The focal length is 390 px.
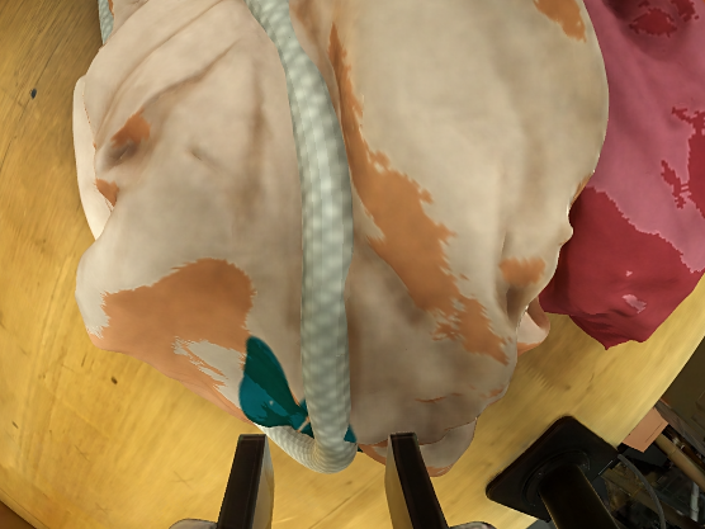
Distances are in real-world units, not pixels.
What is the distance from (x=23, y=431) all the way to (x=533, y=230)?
1.182 ft

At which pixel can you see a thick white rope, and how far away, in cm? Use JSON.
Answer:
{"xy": [327, 445], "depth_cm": 10.3}

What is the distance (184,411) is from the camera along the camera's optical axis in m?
0.200

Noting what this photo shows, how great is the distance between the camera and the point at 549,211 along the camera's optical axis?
64 mm

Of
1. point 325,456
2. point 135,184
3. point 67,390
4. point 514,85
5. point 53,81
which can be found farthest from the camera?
point 67,390

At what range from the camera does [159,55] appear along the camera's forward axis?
8.2 cm

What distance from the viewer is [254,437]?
0.089 m

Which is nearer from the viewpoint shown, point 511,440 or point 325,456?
point 325,456

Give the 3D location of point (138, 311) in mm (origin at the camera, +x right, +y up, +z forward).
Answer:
(-62, -14, 100)

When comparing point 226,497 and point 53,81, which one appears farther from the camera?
point 53,81

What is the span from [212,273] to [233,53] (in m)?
0.052

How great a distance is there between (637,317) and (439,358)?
0.078 meters

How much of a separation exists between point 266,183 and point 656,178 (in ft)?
0.296

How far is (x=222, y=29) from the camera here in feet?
0.264

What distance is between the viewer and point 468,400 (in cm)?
8.8

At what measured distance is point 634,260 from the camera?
0.276 ft

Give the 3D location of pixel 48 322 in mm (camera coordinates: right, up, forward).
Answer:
(-188, -38, 185)

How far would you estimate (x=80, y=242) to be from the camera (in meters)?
0.174
